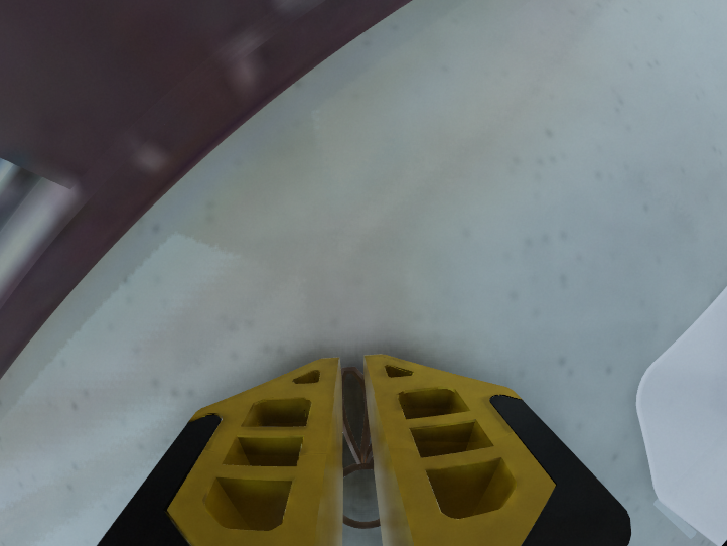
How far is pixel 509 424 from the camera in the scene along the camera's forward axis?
56mm

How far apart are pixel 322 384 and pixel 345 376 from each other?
22mm

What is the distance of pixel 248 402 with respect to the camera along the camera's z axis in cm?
6.8

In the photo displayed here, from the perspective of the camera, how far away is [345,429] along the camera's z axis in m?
0.094

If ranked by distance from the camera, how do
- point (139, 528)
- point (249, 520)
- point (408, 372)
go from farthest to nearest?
point (408, 372) > point (249, 520) > point (139, 528)

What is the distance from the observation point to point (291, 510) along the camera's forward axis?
0.041 meters

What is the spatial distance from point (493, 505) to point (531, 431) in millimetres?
13

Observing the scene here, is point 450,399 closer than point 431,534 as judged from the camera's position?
No

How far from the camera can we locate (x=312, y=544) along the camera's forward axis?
0.117 feet

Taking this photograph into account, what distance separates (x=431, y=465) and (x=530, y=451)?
14 mm

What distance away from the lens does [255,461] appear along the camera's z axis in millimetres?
61

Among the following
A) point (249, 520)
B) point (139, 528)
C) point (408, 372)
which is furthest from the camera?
point (408, 372)

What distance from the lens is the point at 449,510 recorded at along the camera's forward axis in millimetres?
57

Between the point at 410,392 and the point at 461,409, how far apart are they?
0.010 meters

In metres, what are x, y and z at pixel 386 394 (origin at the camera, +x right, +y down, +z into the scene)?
(0.004, 0.022, 0.070)

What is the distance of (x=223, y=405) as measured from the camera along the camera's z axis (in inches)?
2.63

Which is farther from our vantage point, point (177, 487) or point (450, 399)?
point (450, 399)

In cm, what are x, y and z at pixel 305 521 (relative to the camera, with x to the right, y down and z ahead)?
(-0.6, 2.9, 3.9)

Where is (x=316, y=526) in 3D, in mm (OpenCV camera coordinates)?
(-5, 30, 39)

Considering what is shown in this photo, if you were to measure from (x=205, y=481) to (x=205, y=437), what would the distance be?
0.012 metres

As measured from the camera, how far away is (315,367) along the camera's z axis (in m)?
0.084
